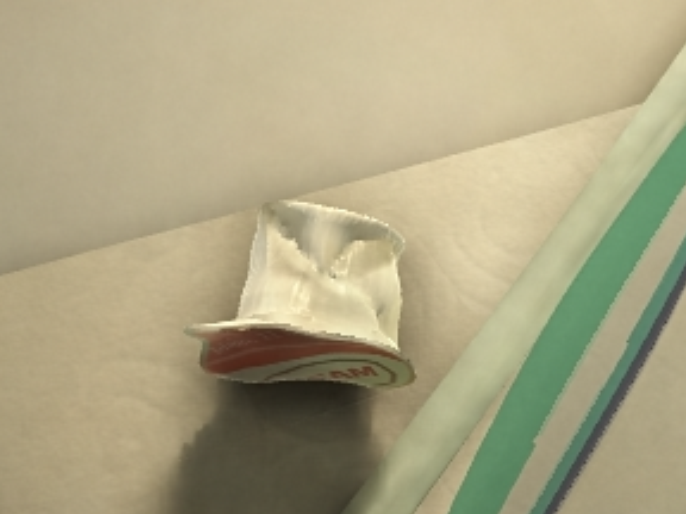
[request] The opened creamer cup at (301,301) — depth? Use inches. Reply in plain English.
[reply] The opened creamer cup at (301,301) sits about 5.5 inches away.
[request] Compute the depth of the point at (222,343) in camera coordinates. Use inches. Reply in plain English.
[reply] The depth is 5.7 inches.
[request] From this vantage point, how far off is the point at (356,320)? Use inches. Reply in plain English.
[reply] The depth is 5.6 inches.
[request] Tell me the distance from the camera to the point at (53,481). Use inches. Reply in plain English.
[reply] Somewhere near 6.4 inches.
[request] Judging from the image, how far is the opened creamer cup at (301,301) from the point at (179,365)? Use inches. Reply in plain English.
[reply] approx 1.5 inches
[request] distance the point at (222,343) and the point at (53,481)
Use inches. Reply in plain English.
[reply] Close to 1.6 inches.
[request] How far back from the lens is the point at (51,381)? Use inches. Reply in plain English.
[reply] Looks like 6.5 inches.
[request] What's the distance from my viewpoint to the point at (365,193)? Use inches. Reply in plain English.
[reply] Maybe 7.1 inches.
